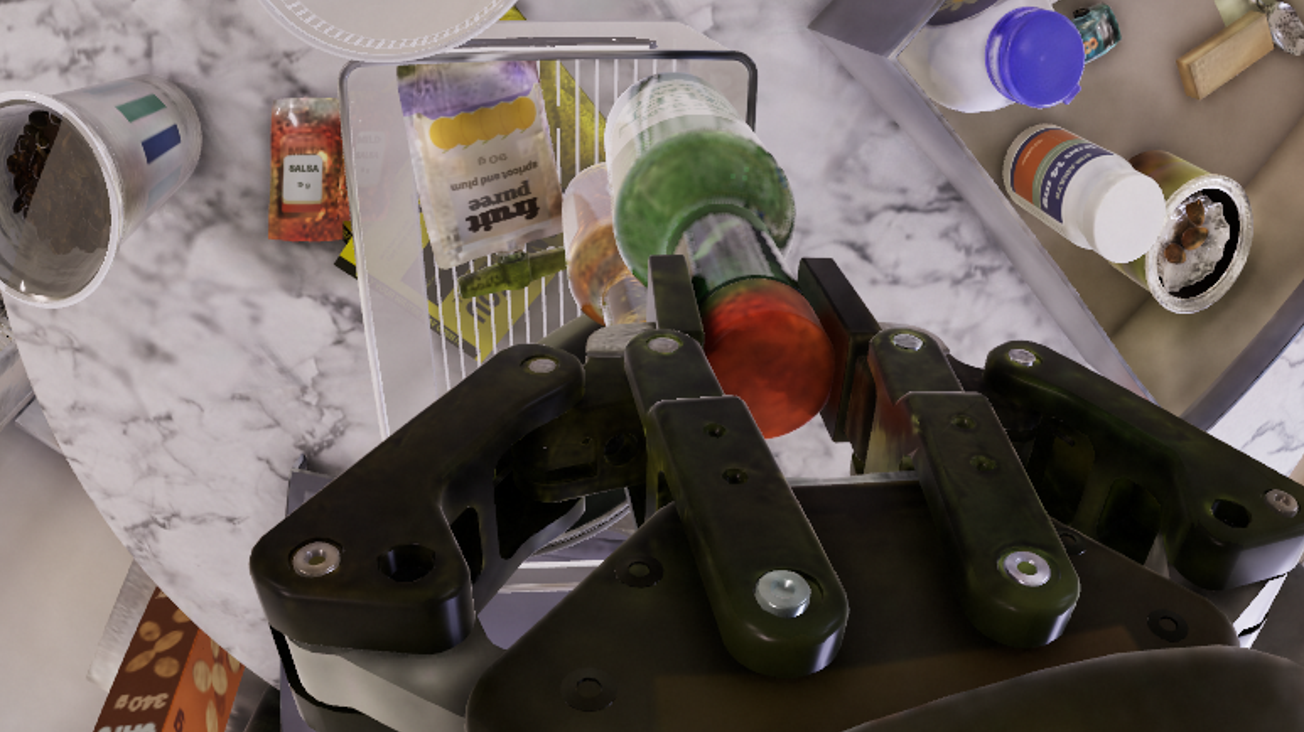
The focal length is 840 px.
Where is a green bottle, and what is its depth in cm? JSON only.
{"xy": [684, 164], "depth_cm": 20.4}
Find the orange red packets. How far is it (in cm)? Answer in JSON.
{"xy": [307, 201], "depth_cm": 42.4}
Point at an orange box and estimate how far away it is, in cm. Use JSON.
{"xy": [169, 672], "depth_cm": 57.7}
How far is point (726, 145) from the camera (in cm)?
20.6
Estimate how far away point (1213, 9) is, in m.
0.416
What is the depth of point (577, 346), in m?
0.389
